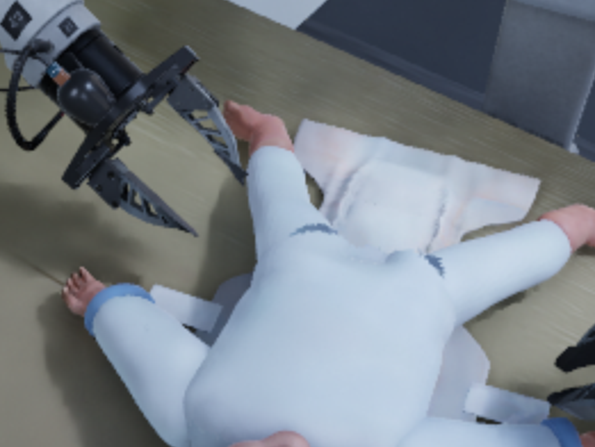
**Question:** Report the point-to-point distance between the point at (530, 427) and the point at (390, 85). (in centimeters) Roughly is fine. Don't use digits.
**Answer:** Forty-four centimetres

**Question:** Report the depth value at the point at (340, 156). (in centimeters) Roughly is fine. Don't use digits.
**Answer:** One hundred one centimetres

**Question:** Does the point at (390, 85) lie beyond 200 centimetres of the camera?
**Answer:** No

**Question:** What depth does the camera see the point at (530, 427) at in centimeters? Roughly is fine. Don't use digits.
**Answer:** Seventy-six centimetres

